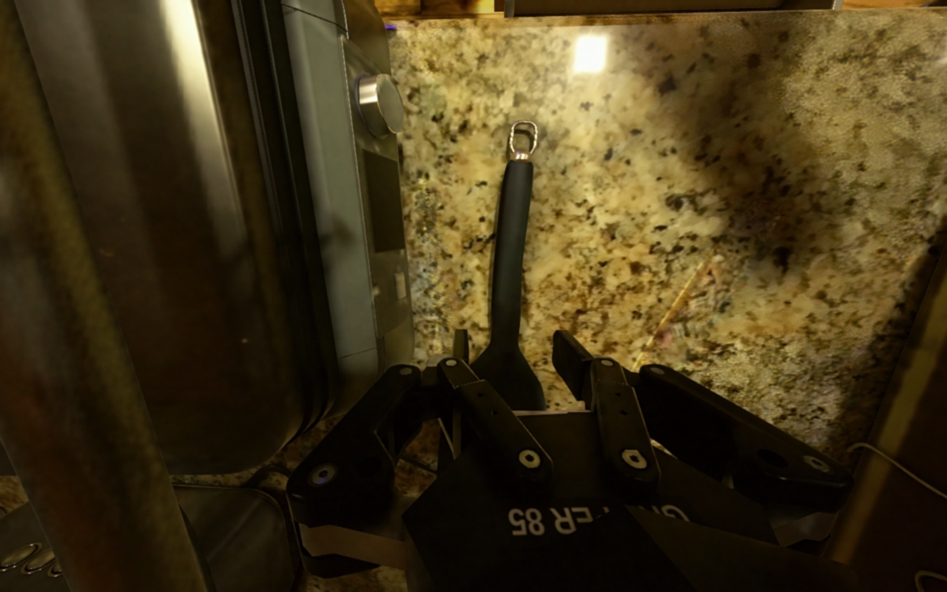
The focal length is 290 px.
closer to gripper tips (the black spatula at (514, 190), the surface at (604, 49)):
The black spatula.
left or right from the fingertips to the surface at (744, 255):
Right.
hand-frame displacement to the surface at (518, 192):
0.6 inches to the right, 3.4 inches up and 2.8 inches forward.
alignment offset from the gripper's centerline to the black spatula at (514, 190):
0.5 inches to the right and 3.5 inches up.
